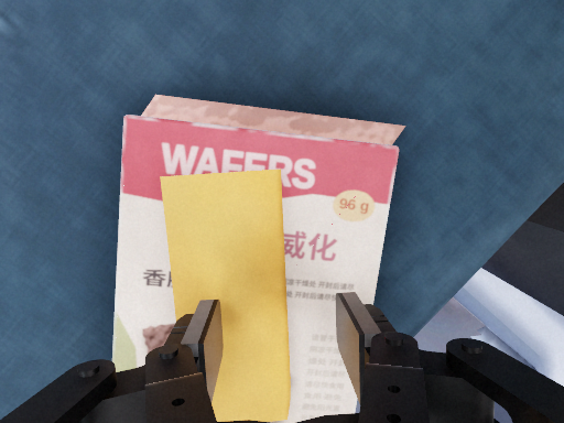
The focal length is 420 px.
The real-world distance between point 188,391 and point 67,409 is approximately 1.1 in.
The segment joining point 61,246 and point 530,414 has a length of 7.2 in.
The Euclidean distance from point 139,43 to point 425,26 measures 4.8 in.
Point 67,409 appears at a camera distance of 3.5 in.
Point 61,246 is at a depth of 7.3 in.
From where the picture was taken, point 139,43 is about 6.8 in away.
The estimated depth of point 530,414 from the camera is 3.3 in.
The camera's distance to point 425,26 comes out to 7.0 in.
